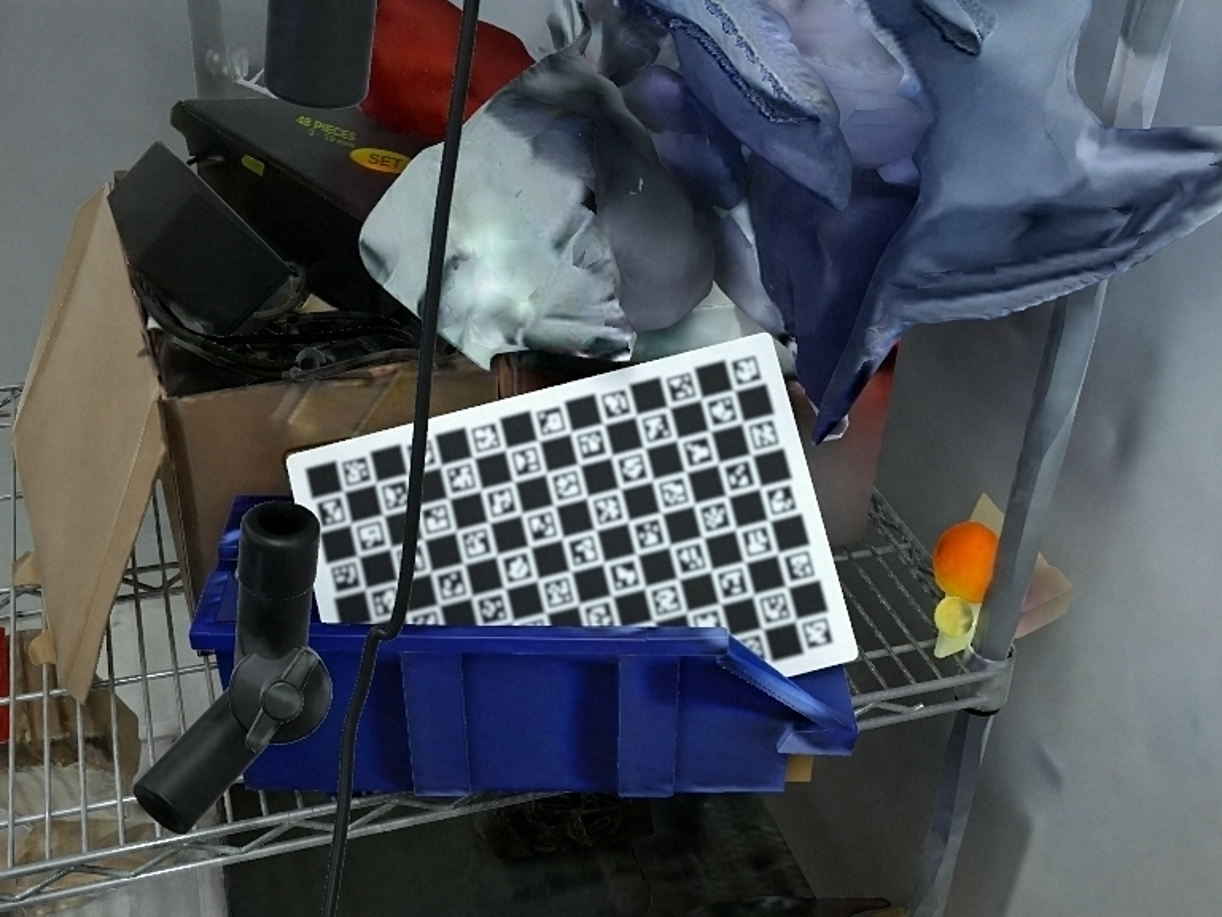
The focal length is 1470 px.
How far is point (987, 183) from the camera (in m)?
0.808
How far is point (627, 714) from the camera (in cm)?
81.1
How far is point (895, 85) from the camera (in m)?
0.854
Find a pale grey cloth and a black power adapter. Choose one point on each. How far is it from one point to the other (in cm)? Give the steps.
Pale grey cloth: at (568, 215), depth ≈ 86.0 cm
Black power adapter: at (182, 233), depth ≈ 97.1 cm
Difference in the image plane ≈ 25.9 cm
Depth difference = 97.1 - 86.0 = 11.1 cm
Straight-line distance = √(difference in the image plane² + depth difference²) = √(25.9² + 11.1²) = 28.2 cm
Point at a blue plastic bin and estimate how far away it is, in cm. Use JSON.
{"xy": [653, 720], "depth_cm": 81.4}
